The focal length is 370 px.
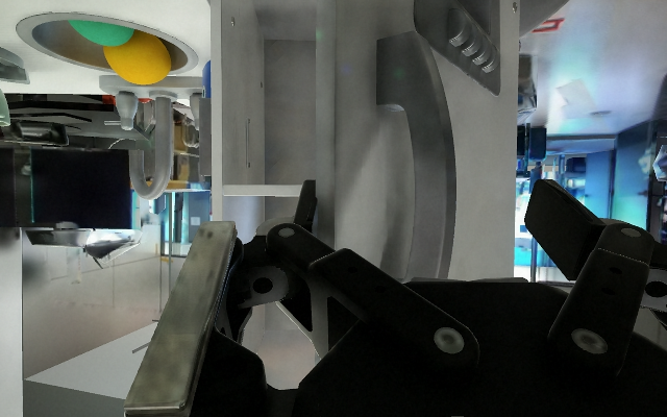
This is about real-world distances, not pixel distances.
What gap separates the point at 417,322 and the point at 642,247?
0.238 feet

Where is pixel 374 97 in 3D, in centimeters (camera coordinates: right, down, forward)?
(1.6, -4.4, 14.8)

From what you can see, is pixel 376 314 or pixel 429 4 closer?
pixel 376 314

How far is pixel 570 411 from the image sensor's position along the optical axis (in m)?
0.064

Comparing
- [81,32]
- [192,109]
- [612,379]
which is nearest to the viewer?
[612,379]

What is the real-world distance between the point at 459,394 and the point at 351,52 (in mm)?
114

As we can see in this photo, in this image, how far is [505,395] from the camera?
6.6 cm

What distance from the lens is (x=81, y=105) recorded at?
4.241 feet

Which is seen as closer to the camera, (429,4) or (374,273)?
(374,273)

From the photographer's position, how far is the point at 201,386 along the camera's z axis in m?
0.066

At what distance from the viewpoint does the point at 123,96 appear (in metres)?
0.503

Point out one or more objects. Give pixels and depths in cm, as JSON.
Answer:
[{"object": "tap spout", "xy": [164, 170], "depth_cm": 51.5}, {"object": "tap knob", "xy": [124, 102], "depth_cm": 50.4}]

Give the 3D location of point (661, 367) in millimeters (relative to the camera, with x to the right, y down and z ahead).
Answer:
(62, 30, 71)

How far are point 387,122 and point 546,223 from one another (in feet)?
0.237

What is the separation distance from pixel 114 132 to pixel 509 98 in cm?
193.2

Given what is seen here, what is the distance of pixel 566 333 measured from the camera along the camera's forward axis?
0.232 feet

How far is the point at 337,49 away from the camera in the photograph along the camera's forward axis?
5.07 inches

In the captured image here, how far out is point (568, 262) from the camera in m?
0.126
